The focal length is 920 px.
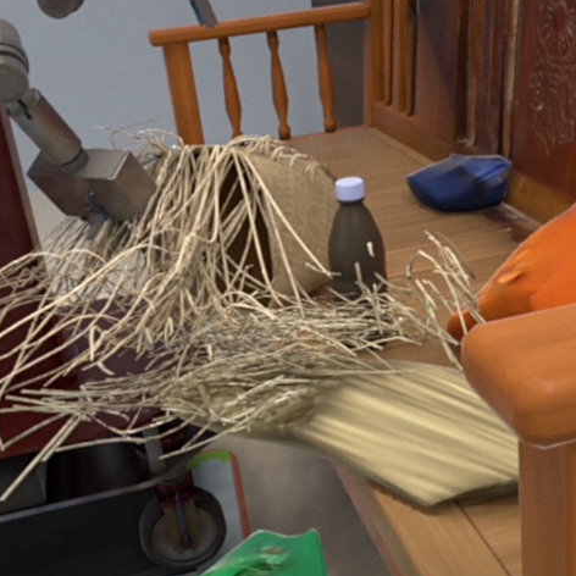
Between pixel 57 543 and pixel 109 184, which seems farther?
pixel 57 543

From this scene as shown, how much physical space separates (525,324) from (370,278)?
2.132 ft

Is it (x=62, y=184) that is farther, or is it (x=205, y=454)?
(x=205, y=454)

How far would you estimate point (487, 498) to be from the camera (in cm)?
81.3

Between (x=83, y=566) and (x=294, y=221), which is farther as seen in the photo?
(x=83, y=566)

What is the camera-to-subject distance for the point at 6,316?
1346 mm

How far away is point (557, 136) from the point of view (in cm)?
142.5

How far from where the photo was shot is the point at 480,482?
0.78 meters

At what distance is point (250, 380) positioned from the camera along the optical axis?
3.099 ft

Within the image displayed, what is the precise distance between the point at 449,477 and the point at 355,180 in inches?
16.30

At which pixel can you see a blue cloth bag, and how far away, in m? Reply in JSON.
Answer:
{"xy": [455, 189], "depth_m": 1.574}

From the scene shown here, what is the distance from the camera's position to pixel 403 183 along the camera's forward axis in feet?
5.99

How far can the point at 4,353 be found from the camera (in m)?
1.36

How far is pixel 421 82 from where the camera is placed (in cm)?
198.1

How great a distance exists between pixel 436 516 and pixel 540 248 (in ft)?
1.11

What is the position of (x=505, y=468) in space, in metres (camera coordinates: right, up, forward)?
(0.188, -0.155, 0.780)

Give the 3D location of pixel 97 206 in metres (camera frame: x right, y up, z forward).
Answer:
(-0.234, 0.099, 1.152)

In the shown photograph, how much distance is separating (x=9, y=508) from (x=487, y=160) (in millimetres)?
975
